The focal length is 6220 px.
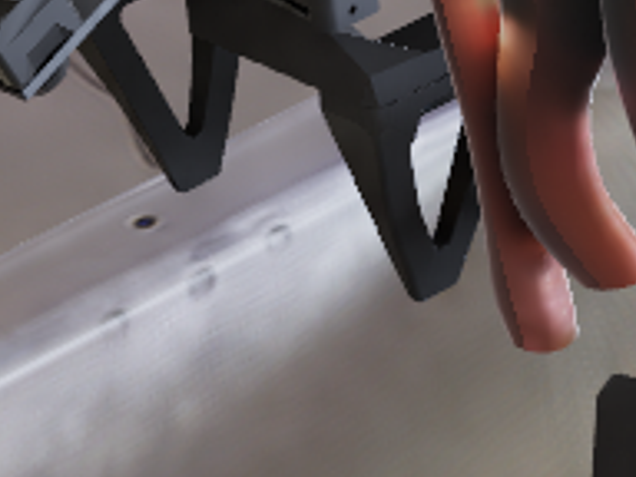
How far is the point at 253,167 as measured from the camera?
1727 mm

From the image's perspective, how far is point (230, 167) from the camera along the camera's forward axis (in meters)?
1.728

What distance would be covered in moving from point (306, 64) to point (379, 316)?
0.213m

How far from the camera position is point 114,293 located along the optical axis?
167.2 cm

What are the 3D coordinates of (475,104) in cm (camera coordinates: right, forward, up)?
(3.4, 132.9, 2.9)

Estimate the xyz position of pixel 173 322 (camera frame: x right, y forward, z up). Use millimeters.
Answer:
(-39, 1684, -23)

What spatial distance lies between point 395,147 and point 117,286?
0.160m

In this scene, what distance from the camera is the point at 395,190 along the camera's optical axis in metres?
1.551

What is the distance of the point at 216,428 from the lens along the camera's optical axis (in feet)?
5.595

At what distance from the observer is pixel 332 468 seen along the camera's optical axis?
1741mm

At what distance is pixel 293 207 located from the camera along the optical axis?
1.710 metres

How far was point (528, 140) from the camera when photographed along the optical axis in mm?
1323

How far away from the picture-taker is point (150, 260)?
1684 mm

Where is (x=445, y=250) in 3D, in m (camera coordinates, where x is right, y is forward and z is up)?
(0.032, 1.582, -0.003)
